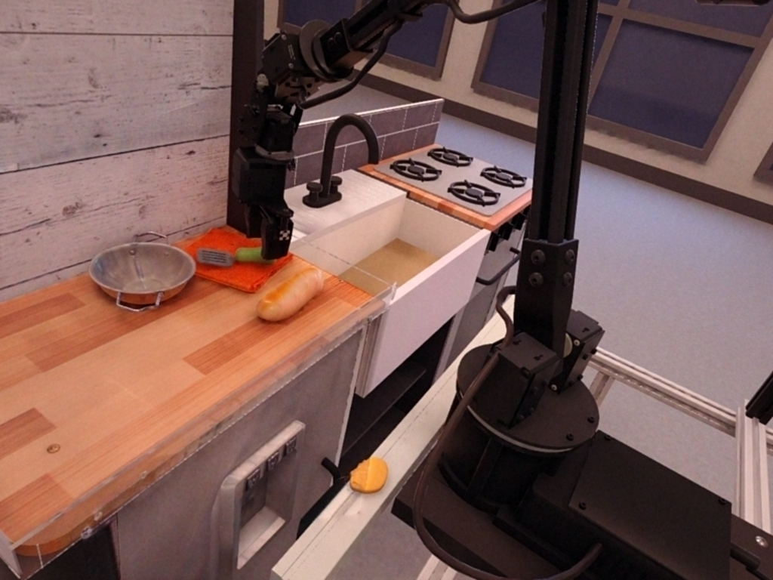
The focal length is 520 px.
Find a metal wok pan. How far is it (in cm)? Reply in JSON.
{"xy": [152, 282], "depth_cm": 54.2}
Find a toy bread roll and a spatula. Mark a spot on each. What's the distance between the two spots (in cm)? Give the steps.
Toy bread roll: pixel (309, 281), depth ≈ 55.7 cm
Spatula: pixel (213, 255), depth ≈ 59.1 cm
Offset across the image ≈ 11.9 cm
Depth offset = 59.1 - 55.7 = 3.4 cm
Distance = √(offset across the image² + depth offset²) = √(11.9² + 3.4²) = 12.4 cm
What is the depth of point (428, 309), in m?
0.750
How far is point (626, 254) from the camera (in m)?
2.175
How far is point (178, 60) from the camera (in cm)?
52.0
